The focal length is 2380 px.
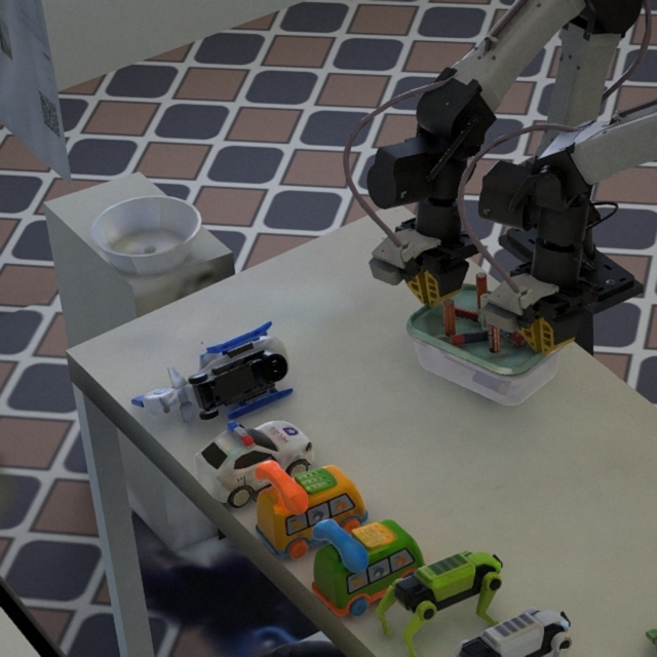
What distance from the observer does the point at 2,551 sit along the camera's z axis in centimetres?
392.4

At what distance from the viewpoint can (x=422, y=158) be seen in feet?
9.372

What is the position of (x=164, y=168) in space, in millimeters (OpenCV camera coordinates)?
(-335, -326, 4871)

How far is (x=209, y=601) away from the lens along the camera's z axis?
12.421 ft

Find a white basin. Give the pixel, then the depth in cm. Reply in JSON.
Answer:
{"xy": [163, 219], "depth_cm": 368.8}

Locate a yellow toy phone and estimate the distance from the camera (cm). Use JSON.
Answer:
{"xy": [326, 496], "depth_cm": 269.8}

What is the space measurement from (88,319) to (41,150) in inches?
37.43

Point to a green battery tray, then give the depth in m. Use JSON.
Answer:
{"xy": [515, 361], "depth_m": 2.878}

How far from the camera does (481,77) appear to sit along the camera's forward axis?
2853mm

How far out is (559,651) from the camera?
2478mm

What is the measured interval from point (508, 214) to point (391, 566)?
46.4 centimetres

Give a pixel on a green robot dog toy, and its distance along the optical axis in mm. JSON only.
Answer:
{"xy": [464, 567], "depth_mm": 2558}

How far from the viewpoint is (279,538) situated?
105.88 inches

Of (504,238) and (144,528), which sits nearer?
(504,238)

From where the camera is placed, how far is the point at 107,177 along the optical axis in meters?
4.862

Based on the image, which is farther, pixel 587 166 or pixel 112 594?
pixel 112 594

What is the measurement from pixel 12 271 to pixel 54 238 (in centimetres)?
81.3

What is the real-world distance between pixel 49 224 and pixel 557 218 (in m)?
1.247

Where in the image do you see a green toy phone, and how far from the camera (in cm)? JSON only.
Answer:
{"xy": [352, 578], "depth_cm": 259.9}

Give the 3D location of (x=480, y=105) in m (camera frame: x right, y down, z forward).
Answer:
(0.183, -0.268, 2.857)

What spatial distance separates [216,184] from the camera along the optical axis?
4.807 meters

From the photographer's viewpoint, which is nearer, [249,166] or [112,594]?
[112,594]
